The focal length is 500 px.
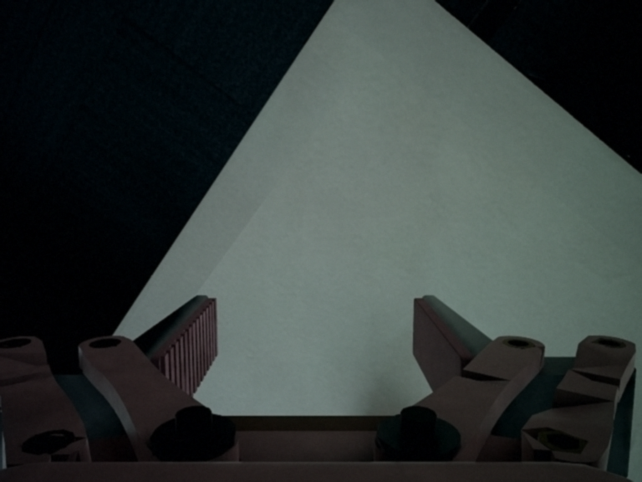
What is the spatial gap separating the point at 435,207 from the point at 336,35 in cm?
9.8

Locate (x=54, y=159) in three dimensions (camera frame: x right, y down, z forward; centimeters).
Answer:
(-61.7, -18.9, 116.2)

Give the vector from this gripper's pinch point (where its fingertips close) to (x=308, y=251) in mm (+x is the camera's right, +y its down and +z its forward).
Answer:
(-5, -22, 105)

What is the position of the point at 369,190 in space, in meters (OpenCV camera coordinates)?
(0.025, -0.026, 0.261)

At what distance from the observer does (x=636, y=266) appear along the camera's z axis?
255mm

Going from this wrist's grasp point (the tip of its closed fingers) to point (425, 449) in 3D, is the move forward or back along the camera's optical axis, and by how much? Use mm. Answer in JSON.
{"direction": "back", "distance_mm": 115}

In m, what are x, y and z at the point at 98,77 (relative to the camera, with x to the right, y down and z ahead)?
(-0.477, -0.350, 1.073)

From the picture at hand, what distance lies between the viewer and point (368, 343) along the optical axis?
296mm

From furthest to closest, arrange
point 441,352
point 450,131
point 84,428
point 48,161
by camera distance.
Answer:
1. point 48,161
2. point 450,131
3. point 441,352
4. point 84,428

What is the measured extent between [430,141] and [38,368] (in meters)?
0.203

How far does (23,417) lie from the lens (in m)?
0.072

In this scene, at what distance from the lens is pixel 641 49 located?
2.051 ft

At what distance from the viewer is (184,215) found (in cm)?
116.6

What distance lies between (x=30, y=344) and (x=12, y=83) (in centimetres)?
123.9

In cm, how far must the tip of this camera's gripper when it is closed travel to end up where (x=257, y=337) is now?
14.1

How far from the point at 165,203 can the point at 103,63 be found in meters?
0.322

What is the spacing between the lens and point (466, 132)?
9.56 inches

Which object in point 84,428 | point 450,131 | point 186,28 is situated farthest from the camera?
point 186,28

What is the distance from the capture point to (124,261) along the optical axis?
48.72 inches

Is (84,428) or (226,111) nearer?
(84,428)

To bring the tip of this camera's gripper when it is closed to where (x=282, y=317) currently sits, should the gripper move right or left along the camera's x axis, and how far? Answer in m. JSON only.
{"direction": "left", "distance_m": 0.021}

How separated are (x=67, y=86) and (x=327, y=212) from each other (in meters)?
1.043

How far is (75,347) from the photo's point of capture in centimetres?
105.0

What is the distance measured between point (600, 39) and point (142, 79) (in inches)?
33.52

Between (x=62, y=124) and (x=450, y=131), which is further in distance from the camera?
(x=62, y=124)

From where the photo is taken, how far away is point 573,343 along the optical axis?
27.6 centimetres

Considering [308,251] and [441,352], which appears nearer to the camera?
[441,352]
